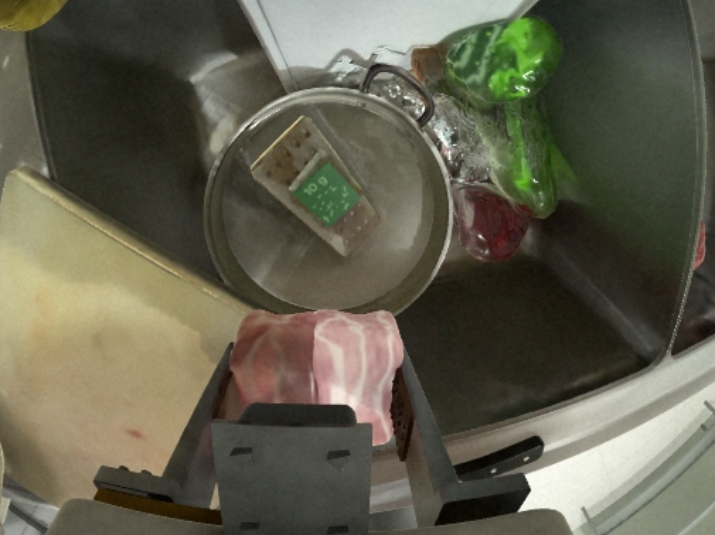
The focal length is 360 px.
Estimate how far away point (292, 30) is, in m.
0.257
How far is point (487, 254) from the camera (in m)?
0.356
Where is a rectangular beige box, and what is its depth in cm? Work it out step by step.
Location: (346, 235)
Edges: (297, 214), (345, 167)
Span in pixels = √((345 - 297)² + (214 - 167)²) = 67 px
True span ≈ 6.7 cm
Distance = focal length · true span / span in pixels = 360 · 6.7 / 67 = 36.0 cm
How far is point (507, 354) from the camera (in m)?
0.338
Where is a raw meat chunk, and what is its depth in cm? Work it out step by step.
Location: (256, 365)
Edges: (229, 359), (312, 358)
Span in pixels = √((312 - 229)² + (359 - 358)²) = 83 px
True span ≈ 3.4 cm
Distance = focal length · true span / span in pixels = 360 · 3.4 / 83 = 14.7 cm
